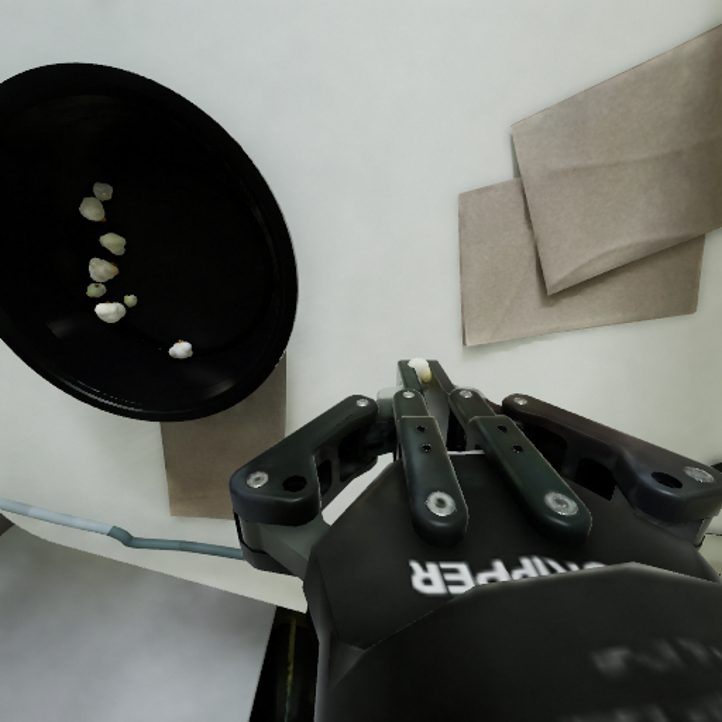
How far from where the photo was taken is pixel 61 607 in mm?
711

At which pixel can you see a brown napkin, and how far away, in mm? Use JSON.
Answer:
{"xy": [498, 231], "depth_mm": 210}

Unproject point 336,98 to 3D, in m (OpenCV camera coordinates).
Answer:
(-0.015, -0.155, 0.186)

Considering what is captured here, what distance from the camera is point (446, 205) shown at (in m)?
0.206

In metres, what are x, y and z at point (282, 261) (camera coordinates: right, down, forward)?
(-0.041, -0.052, 0.167)

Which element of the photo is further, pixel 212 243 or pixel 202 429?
pixel 202 429

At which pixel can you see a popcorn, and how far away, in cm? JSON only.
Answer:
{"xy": [98, 267], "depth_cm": 20.6}

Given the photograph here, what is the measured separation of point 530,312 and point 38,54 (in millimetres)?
340

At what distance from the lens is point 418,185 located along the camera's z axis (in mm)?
202

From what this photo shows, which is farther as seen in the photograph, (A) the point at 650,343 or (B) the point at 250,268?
(A) the point at 650,343

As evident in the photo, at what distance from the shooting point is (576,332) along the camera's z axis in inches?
9.29

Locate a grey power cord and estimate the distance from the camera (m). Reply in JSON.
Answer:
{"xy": [44, 512], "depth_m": 0.266}

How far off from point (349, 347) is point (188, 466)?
18.1 cm

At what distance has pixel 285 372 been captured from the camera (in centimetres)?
24.7

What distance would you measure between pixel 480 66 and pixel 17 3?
257 mm

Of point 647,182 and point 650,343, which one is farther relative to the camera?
point 650,343

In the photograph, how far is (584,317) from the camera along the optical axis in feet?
0.754

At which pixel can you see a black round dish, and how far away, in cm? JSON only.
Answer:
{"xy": [236, 236], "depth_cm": 20.9}

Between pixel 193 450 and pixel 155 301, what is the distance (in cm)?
13.0

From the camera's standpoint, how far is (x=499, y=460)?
83 mm

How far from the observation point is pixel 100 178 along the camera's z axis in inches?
7.71

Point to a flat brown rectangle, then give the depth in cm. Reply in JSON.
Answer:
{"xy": [646, 143], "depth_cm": 19.0}
